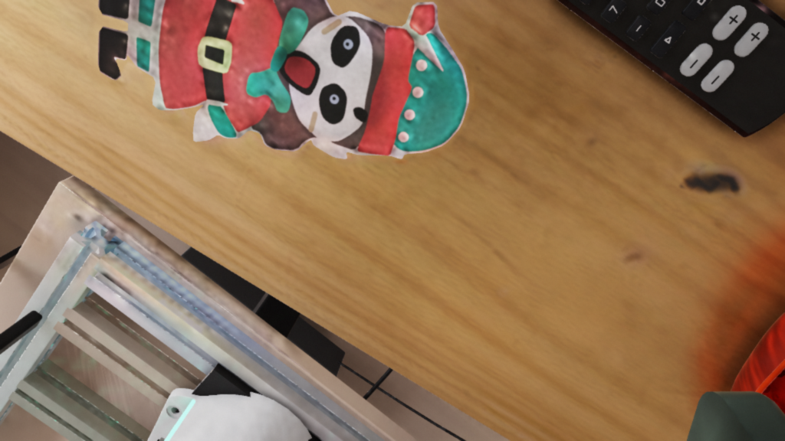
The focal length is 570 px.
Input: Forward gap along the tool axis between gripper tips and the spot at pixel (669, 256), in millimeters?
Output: Still 150 millimeters.
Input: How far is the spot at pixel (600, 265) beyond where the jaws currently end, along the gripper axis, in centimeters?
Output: Still 15.4 centimeters.
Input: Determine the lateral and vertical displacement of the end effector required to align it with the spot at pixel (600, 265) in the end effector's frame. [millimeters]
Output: Move 100 millimeters right and 80 millimeters down.
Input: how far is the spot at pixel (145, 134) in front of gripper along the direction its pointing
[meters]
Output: 0.192 meters more.
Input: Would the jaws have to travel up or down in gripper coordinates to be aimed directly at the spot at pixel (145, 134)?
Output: Move down.
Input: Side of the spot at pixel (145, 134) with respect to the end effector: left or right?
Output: Left for the spot at pixel (145, 134).
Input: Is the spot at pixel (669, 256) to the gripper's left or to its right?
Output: The spot at pixel (669, 256)? right.
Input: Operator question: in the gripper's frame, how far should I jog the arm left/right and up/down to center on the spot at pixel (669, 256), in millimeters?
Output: The gripper should go 127 millimeters right and 73 millimeters down.
